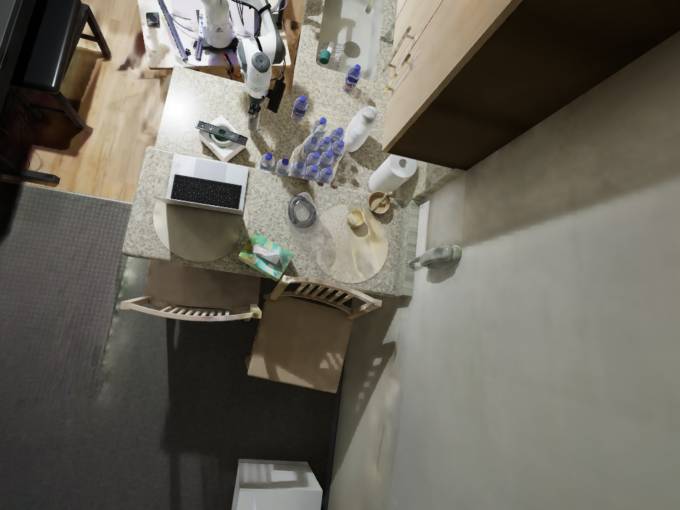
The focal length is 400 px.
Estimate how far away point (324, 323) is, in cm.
204.8
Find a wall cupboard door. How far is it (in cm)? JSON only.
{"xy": [409, 101], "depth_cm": 123.8}
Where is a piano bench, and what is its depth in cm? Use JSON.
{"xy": [57, 36], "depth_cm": 214.1}
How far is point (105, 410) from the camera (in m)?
2.32
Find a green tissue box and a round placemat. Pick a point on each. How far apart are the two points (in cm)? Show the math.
Green tissue box: pixel (253, 260), depth ≈ 162.1 cm
Round placemat: pixel (195, 230), depth ≈ 167.3 cm
Gap across the image ≈ 28.3 cm
Depth gap = 167.3 − 162.1 = 5.2 cm
Distance = √(gap across the image² + depth gap²) = √(28.3² + 5.2²) = 28.8 cm
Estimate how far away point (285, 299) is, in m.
2.02
